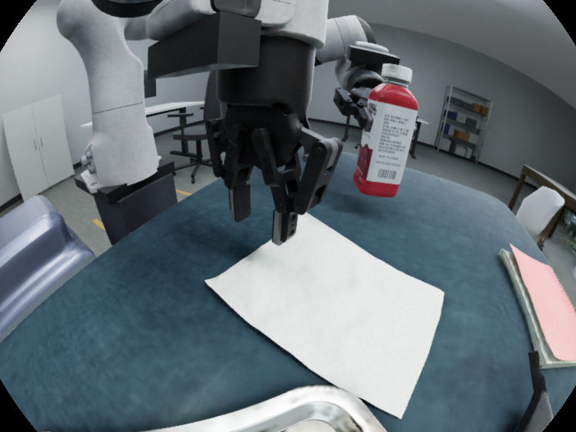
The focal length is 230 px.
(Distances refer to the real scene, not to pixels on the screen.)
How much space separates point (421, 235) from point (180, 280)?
0.324 meters

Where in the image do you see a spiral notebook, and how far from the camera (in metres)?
[530, 290], 0.168 metres

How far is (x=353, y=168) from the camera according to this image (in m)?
0.522

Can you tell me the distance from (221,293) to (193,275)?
0.045 meters

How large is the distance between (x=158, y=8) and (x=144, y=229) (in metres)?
0.264

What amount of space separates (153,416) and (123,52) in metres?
0.462

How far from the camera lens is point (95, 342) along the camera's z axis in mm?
126

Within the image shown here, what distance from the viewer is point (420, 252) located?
267mm

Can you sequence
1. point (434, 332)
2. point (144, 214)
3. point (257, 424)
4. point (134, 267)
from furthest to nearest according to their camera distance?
point (144, 214), point (134, 267), point (434, 332), point (257, 424)

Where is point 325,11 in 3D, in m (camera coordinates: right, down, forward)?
(0.026, -0.143, 0.114)

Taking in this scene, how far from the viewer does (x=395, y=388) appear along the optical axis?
0.124 m

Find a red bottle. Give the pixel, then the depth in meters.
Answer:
(384,178), 0.292 meters

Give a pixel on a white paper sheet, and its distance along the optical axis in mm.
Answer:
(379, 311), 188 mm

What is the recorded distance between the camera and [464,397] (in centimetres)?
10.4

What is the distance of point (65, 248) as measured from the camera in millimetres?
263

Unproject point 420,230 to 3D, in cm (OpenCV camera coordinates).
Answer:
(20.4, 2.3, 31.3)

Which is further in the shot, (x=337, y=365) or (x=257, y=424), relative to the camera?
(x=337, y=365)

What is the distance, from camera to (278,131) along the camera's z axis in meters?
0.157

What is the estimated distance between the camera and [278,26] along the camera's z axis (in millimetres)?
103

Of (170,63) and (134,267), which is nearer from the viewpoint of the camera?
(170,63)
